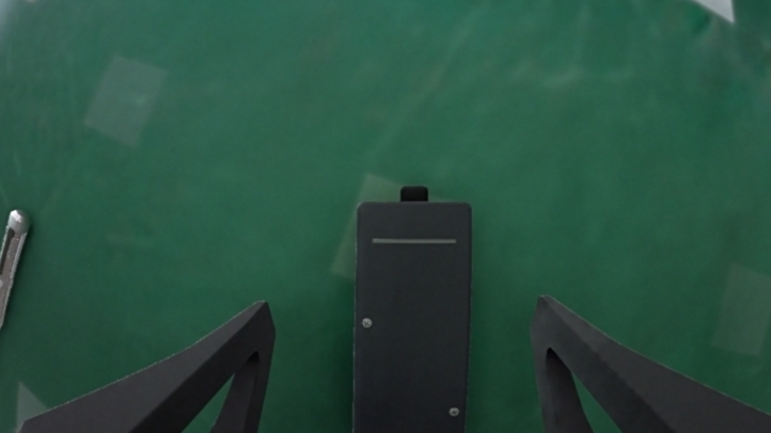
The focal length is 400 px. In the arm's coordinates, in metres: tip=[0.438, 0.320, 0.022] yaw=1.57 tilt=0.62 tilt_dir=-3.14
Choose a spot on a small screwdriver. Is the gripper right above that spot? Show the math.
Small screwdriver: pixel (10, 263)
Spot straight below the gripper: (402, 304)
Error right in the picture ≈ -0.249 m
Error up in the picture ≈ -0.007 m (as if seen from straight overhead; perspective puts the point's pixel above the landing spot)
Picture right, in the arm's axes = (cos(yaw), sin(yaw)) = (cos(1.57), sin(1.57)) = (0.001, 1.000)
Picture up, in the arm's axes = (-sin(yaw), cos(yaw)) = (-1.000, 0.001)
Move = error right × picture right + error up × picture up = -0.249 × (0.001, 1.000) + (-0.007) × (-1.000, 0.001) = (0.007, -0.249) m
Target = tip + move = (0.438, 0.320) + (0.007, -0.249) = (0.445, 0.071) m
Distance to move = √(0.007² + (-0.249)²) = 0.249 m
Lined up (within 0.02 m)? 0.249 ≥ 0.02, so no
